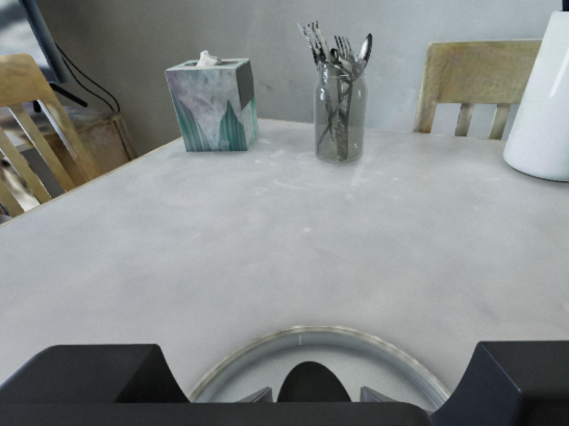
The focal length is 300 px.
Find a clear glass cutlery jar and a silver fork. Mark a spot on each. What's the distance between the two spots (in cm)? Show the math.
Clear glass cutlery jar: pixel (340, 127), depth: about 42.4 cm
Silver fork: pixel (318, 55), depth: about 41.6 cm
Offset across the image: about 10.2 cm
Depth offset = 42.4 - 41.6 = 0.8 cm
Total distance = sqrt(offset across the image^2 + depth offset^2) = sqrt(10.2^2 + 0.8^2) = 10.2 cm
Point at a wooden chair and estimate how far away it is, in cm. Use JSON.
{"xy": [443, 69], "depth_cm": 53.8}
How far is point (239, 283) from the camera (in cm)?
26.7
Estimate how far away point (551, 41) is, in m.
0.346
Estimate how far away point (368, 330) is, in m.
0.224
